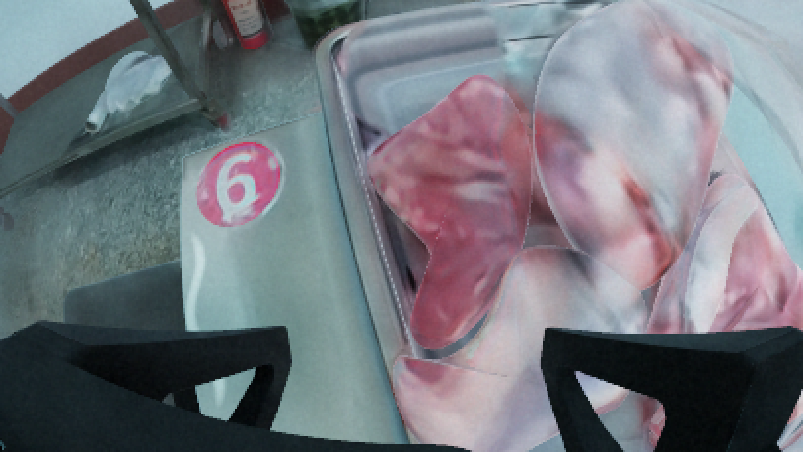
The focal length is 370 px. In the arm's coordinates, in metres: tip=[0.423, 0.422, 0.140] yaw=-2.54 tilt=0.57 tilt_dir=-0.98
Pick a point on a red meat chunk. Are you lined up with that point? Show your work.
Red meat chunk: pixel (452, 154)
Spot straight below the gripper: (417, 357)
Offset right in the picture ~ 0.020 m
Offset up in the picture ~ 0.109 m
Picture right, in the arm's axes = (cos(yaw), sin(yaw)) = (cos(-2.54), sin(-2.54)) = (-0.824, -0.566)
Picture up, in the arm's axes = (-sin(yaw), cos(yaw)) = (0.566, -0.824)
Move = offset right * picture right + offset up * picture up = 0.020 * (-0.824, -0.566) + 0.109 * (0.566, -0.824) = (0.045, -0.101) m
Goal = tip + move = (0.423, 0.422) + (0.045, -0.101) = (0.468, 0.321) m
Distance to move = sqrt(0.045**2 + (-0.101)**2) = 0.111 m
Lined up (within 0.02 m)? 0.111 >= 0.02, so no
